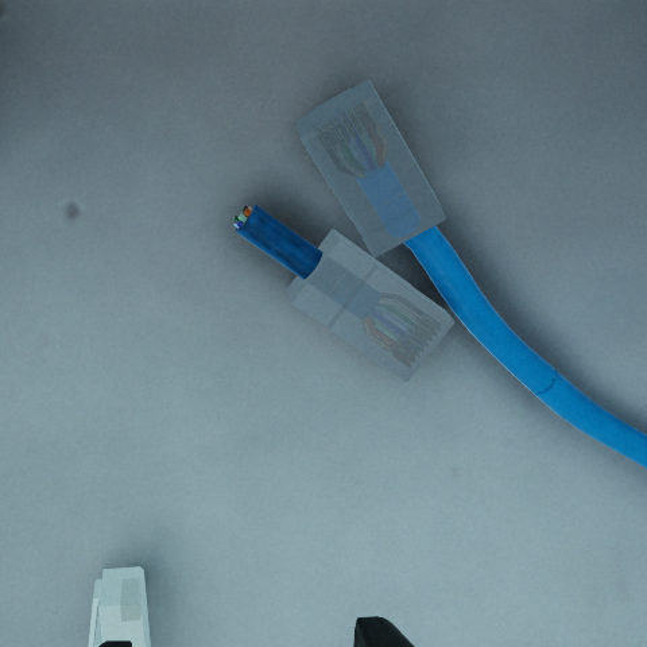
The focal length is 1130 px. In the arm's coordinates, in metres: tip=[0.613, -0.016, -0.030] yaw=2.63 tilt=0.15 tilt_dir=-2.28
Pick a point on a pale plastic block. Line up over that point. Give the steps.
Pale plastic block: pixel (113, 604)
Spot straight below the gripper: (217, 421)
Offset right in the picture ≈ -0.017 m
Offset up in the picture ≈ -0.025 m
Picture right, in the arm's axes = (cos(yaw), sin(yaw)) = (cos(2.63), sin(2.63)) = (-0.872, 0.490)
Picture up, in the arm's axes = (-sin(yaw), cos(yaw)) = (-0.490, -0.872)
Move = offset right × picture right + offset up × picture up = -0.017 × (-0.872, 0.490) + (-0.025) × (-0.490, -0.872) = (0.027, 0.013) m
Goal = tip + move = (0.613, -0.016) + (0.027, 0.013) = (0.640, -0.003) m
Length of the move = √(0.027² + 0.013²) = 0.030 m
Lined up before the move (within 0.02 m)? 0.030 ≥ 0.02, so no
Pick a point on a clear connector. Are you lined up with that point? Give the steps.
Clear connector: pixel (374, 151)
Spot straight below the gripper: (217, 421)
Offset right in the picture ≈ 0.021 m
Offset up in the picture ≈ 0.044 m
Picture right, in the arm's axes = (cos(yaw), sin(yaw)) = (cos(2.63), sin(2.63)) = (-0.872, 0.490)
Picture up, in the arm's axes = (-sin(yaw), cos(yaw)) = (-0.490, -0.872)
Move = offset right × picture right + offset up × picture up = 0.021 × (-0.872, 0.490) + 0.044 × (-0.490, -0.872) = (-0.040, -0.028) m
Goal = tip + move = (0.613, -0.016) + (-0.040, -0.028) = (0.573, -0.044) m
Length of the move = √((-0.040)² + (-0.028)²) = 0.049 m
Lined up (within 0.02 m)? 0.049 ≥ 0.02, so no
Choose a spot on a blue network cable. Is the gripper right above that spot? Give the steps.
Blue network cable: pixel (479, 314)
Spot straight below the gripper: (217, 421)
Offset right in the picture ≈ 0.039 m
Offset up in the picture ≈ 0.018 m
Picture right, in the arm's axes = (cos(yaw), sin(yaw)) = (cos(2.63), sin(2.63)) = (-0.872, 0.490)
Picture up, in the arm's axes = (-sin(yaw), cos(yaw)) = (-0.490, -0.872)
Move = offset right × picture right + offset up × picture up = 0.039 × (-0.872, 0.490) + 0.018 × (-0.490, -0.872) = (-0.043, 0.003) m
Goal = tip + move = (0.613, -0.016) + (-0.043, 0.003) = (0.570, -0.013) m
Length of the move = √((-0.043)² + 0.003²) = 0.043 m
Lined up (within 0.02 m)? 0.043 ≥ 0.02, so no
